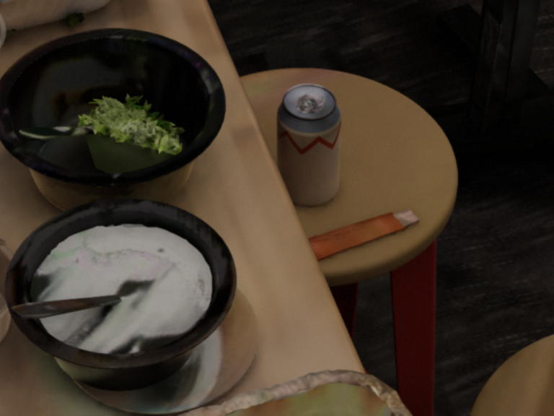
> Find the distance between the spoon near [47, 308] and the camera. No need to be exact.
114 cm
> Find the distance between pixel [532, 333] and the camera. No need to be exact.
256 cm
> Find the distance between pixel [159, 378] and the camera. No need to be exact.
120 cm
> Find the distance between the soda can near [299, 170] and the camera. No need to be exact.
173 cm
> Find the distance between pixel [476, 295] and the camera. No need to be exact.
262 cm
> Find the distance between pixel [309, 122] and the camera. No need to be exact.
169 cm
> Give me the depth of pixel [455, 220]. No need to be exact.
273 cm
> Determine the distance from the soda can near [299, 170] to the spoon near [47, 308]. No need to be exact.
63 cm
